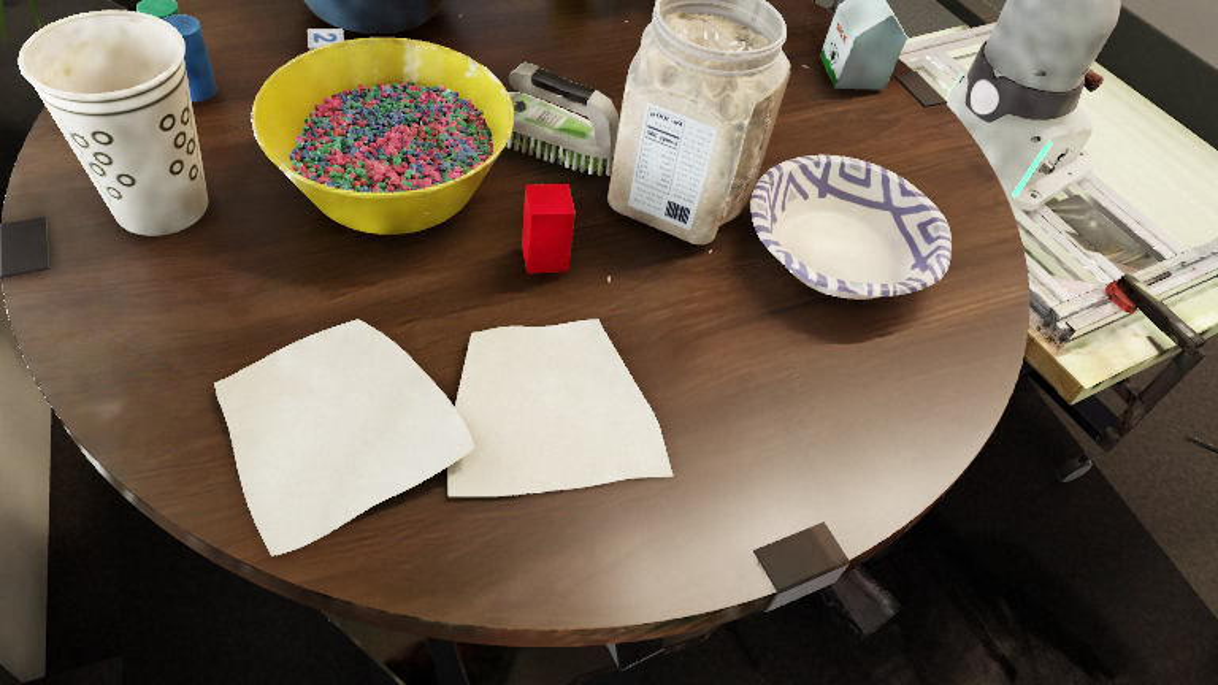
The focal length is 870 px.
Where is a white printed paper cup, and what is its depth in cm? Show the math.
Pixel: (132, 67)
Endpoints: (74, 153), (187, 80)
Apparent size = √((187 − 74)² + (153 − 80)²) = 135 px
Real size ≈ 8.2 cm
Depth = focal length × real size ÷ apparent size = 870 × 8.2 ÷ 135 = 52.8 cm
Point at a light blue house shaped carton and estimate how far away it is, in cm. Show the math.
Pixel: (873, 45)
Endpoints: (828, 32), (898, 58)
Apparent size = √((898 − 828)² + (58 − 32)²) = 75 px
Real size ≈ 6.9 cm
Depth = focal length × real size ÷ apparent size = 870 × 6.9 ÷ 75 = 80.0 cm
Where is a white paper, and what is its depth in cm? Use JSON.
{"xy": [519, 416], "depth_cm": 53.5}
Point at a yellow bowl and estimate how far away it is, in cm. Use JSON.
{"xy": [286, 83], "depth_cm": 62.2}
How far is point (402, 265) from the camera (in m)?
0.603
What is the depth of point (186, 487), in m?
0.482
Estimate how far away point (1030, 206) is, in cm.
103.0
